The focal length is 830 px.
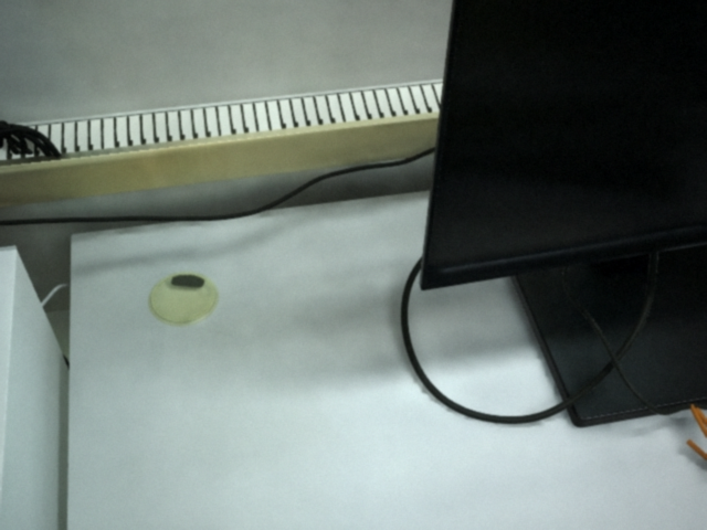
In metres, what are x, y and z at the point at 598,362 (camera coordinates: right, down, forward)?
(0.242, 0.097, 0.827)

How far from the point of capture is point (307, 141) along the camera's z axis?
85.2 centimetres

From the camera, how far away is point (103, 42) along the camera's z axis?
2.605ft

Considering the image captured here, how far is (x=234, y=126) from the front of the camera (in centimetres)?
84.2

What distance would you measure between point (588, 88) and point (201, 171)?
0.433 m

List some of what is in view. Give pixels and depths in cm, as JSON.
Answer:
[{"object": "black cable", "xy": [333, 173], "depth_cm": 87.5}]

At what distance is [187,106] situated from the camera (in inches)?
33.62

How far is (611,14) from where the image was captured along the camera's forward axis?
20.04 inches

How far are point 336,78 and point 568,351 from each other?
37.1 cm

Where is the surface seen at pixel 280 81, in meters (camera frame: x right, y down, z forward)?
(-0.077, -0.192, 0.871)

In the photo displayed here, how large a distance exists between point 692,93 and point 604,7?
0.374ft

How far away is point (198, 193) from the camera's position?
3.173ft

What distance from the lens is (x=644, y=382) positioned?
814mm

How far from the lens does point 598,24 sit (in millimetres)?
513

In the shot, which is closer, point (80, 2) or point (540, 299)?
point (80, 2)

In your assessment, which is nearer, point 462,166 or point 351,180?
point 462,166

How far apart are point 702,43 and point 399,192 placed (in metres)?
0.526

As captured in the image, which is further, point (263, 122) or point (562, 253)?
point (263, 122)
